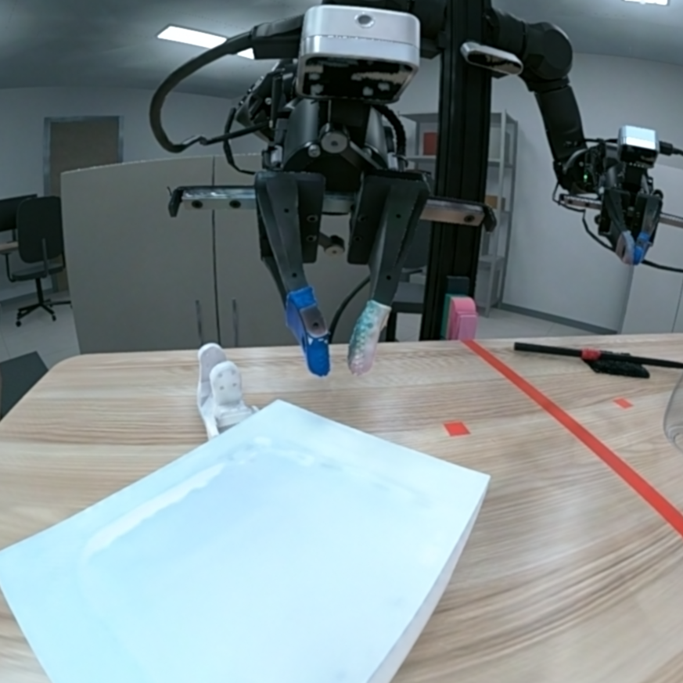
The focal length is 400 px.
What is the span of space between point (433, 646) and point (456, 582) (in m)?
0.04

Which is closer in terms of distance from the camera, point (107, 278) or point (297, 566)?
point (297, 566)

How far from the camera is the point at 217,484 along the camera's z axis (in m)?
0.14

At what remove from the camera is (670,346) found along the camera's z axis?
55.3cm

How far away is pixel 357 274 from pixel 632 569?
38.90 inches

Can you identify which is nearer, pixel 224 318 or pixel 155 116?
pixel 155 116

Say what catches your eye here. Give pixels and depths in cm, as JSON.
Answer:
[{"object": "black rod", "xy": [581, 354], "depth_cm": 46.1}, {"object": "white box", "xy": [194, 579], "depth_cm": 9.6}]

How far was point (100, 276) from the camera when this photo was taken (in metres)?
0.96

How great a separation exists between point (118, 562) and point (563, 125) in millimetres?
742

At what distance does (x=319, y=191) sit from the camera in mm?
162

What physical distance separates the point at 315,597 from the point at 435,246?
543 mm

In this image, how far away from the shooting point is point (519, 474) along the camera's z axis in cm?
26.0

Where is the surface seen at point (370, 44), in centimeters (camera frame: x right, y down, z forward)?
(1.0, -10.0, 10.8)

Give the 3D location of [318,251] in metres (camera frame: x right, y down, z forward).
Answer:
(-0.061, -0.241, 1.049)

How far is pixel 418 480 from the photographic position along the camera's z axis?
0.14 meters

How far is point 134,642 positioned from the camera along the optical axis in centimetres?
7.2

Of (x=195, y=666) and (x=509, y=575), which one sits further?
(x=509, y=575)

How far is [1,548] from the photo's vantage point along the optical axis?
15.5 cm
